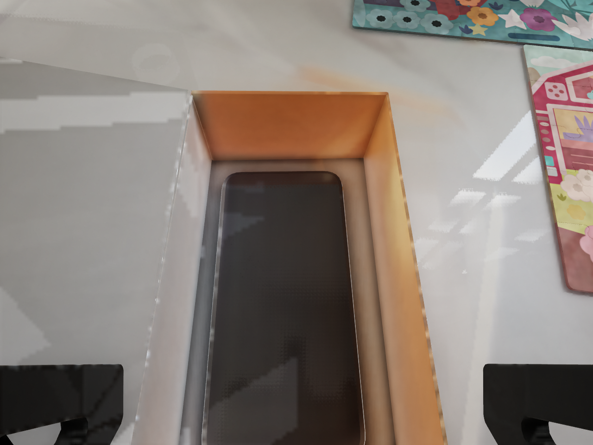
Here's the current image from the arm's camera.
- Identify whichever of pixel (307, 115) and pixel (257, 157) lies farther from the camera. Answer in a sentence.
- Of pixel (307, 115) and pixel (257, 157), the one with the larger depth is pixel (257, 157).
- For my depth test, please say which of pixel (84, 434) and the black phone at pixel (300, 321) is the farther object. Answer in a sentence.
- Ranking pixel (84, 434) and the black phone at pixel (300, 321) by depth, the farther comes out as the black phone at pixel (300, 321).
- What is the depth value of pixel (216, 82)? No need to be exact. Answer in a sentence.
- Relative to the camera, pixel (216, 82) sits at a depth of 30 centimeters.
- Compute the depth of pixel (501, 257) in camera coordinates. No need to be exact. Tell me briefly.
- The range from the camera to pixel (501, 257) is 23 centimeters.
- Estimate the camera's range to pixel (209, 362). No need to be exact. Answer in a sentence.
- As far as I can tell, pixel (209, 362) is 19 centimeters from the camera.
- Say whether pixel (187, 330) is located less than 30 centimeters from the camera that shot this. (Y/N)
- Y
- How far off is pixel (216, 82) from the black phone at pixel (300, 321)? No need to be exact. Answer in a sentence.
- Pixel (216, 82) lies at a distance from the black phone at pixel (300, 321) of about 22 centimeters.
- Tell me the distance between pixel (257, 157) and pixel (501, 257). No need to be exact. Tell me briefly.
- As the crow flies, pixel (257, 157) to pixel (501, 257) is 18 centimeters.
